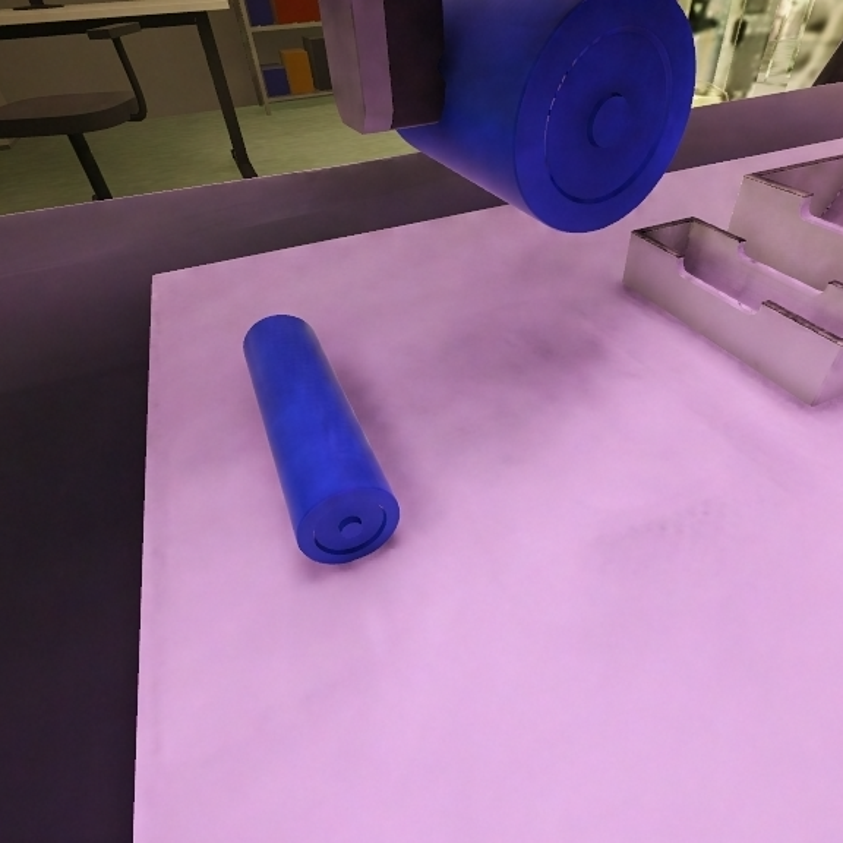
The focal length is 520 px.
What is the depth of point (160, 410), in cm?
9.9
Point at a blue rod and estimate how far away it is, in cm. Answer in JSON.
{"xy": [338, 488], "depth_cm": 6.3}
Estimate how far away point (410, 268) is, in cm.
14.1
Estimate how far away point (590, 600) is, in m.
0.066
